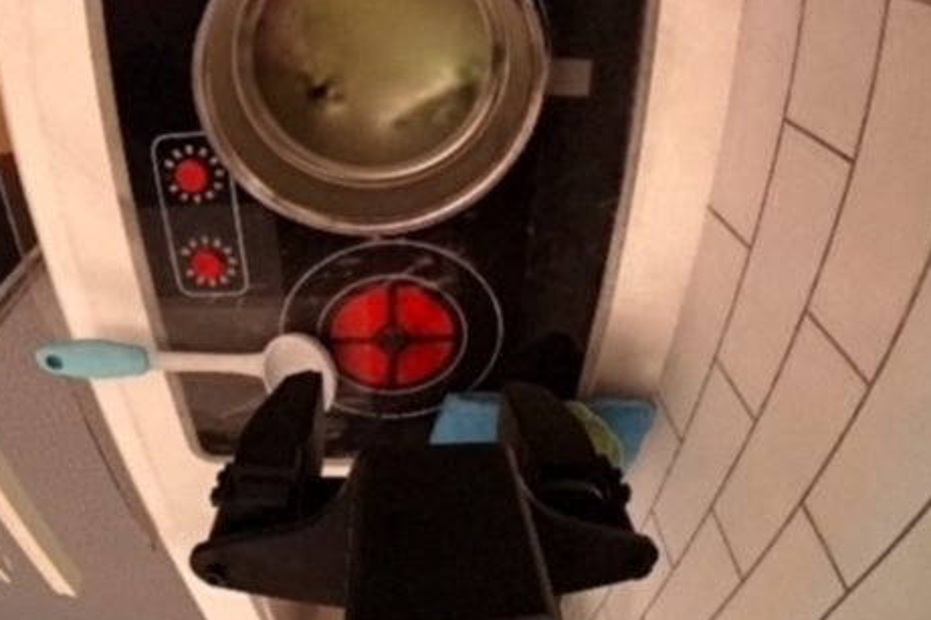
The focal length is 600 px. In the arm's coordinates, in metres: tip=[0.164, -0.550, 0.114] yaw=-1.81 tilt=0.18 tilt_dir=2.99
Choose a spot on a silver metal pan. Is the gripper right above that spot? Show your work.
Silver metal pan: pixel (336, 67)
Spot straight below the gripper: (408, 290)
Gap right in the picture ≈ -0.025 m
Gap up in the picture ≈ 0.087 m
Picture right, in the arm's axes = (cos(yaw), sin(yaw)) = (cos(-1.81), sin(-1.81)) = (-0.237, -0.972)
Picture up, in the arm's axes = (-sin(yaw), cos(yaw)) = (0.972, -0.237)
Move = gap right * picture right + gap up * picture up = -0.025 * (-0.237, -0.972) + 0.087 * (0.972, -0.237) = (0.090, 0.004) m
Goal = tip + move = (0.164, -0.550) + (0.090, 0.004) = (0.254, -0.546) m
Length of the move = sqrt(0.090^2 + 0.004^2) = 0.090 m
Lined up (within 0.02 m)? 0.090 >= 0.02, so no
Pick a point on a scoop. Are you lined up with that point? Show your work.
Scoop: pixel (287, 358)
Spot straight below the gripper: (408, 290)
Gap right in the picture ≈ -0.051 m
Gap up in the picture ≈ -0.033 m
Picture right, in the arm's axes = (cos(yaw), sin(yaw)) = (cos(-1.81), sin(-1.81)) = (-0.237, -0.972)
Picture up, in the arm's axes = (-sin(yaw), cos(yaw)) = (0.972, -0.237)
Move = gap right * picture right + gap up * picture up = -0.051 * (-0.237, -0.972) + (-0.033) * (0.972, -0.237) = (-0.020, 0.057) m
Goal = tip + move = (0.164, -0.550) + (-0.020, 0.057) = (0.144, -0.493) m
Length of the move = sqrt((-0.020)^2 + 0.057^2) = 0.060 m
Lined up (within 0.02 m)? 0.060 >= 0.02, so no
